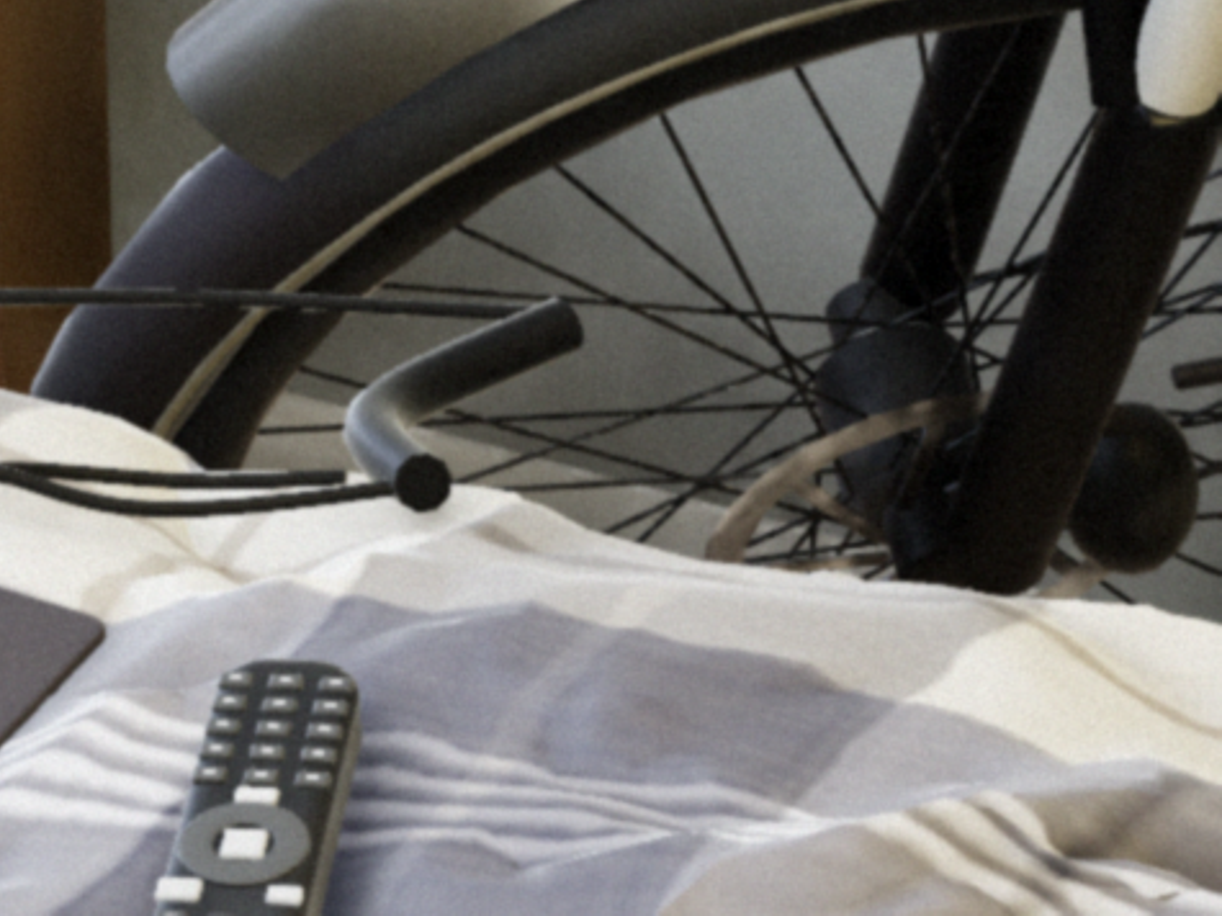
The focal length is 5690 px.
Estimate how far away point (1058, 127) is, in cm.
243.2
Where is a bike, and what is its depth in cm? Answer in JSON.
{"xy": [508, 47], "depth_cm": 188.2}
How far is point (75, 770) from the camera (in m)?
1.36
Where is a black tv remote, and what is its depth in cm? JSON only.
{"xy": [255, 726], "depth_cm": 132.2}
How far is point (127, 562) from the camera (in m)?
1.48
